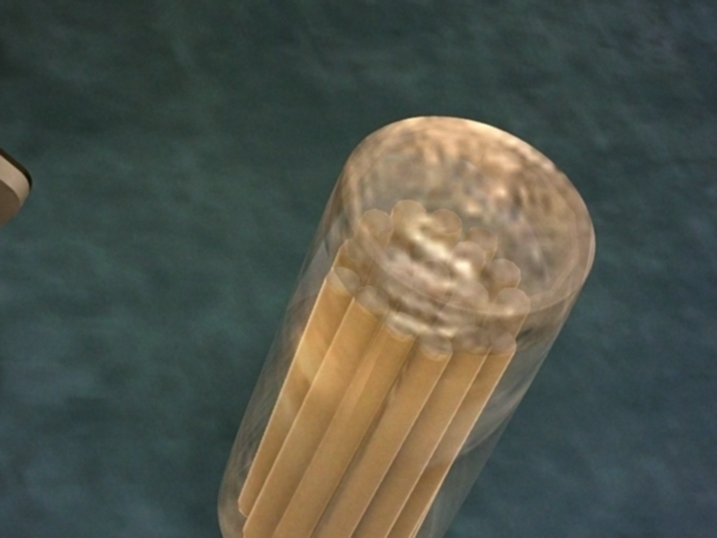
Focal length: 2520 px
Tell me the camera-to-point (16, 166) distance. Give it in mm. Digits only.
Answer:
497
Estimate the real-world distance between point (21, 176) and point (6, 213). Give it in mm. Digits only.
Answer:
8
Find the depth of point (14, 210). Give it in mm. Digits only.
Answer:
498
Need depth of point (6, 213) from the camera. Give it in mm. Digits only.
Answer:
499
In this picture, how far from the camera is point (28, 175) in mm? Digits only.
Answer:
499
